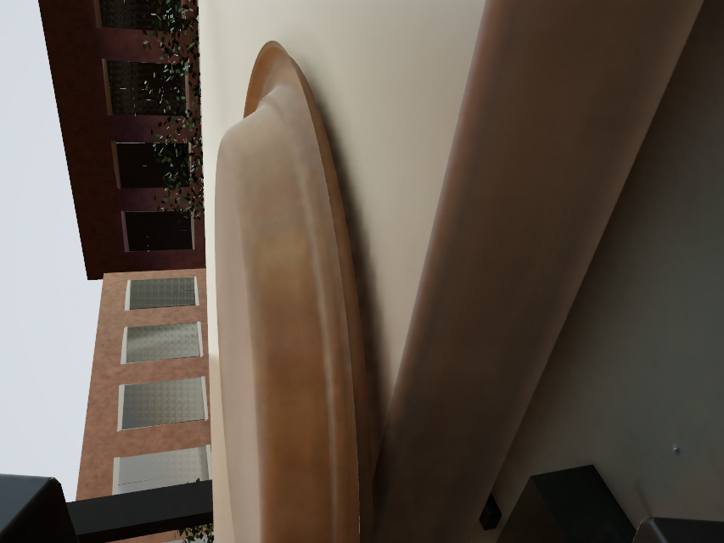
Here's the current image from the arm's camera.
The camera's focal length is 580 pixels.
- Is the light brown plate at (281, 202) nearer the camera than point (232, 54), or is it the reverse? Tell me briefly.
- That's the light brown plate at (281, 202).
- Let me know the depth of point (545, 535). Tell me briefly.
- Close to 111.7 centimetres.
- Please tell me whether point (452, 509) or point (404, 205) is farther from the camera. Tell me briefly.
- Point (452, 509) is the farther one.
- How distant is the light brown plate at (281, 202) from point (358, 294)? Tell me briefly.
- Roughly 3.6 centimetres in a straight line.
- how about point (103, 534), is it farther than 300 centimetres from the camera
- no
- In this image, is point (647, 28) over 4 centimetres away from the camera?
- yes
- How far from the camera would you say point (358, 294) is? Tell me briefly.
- I'd estimate 12.6 centimetres.
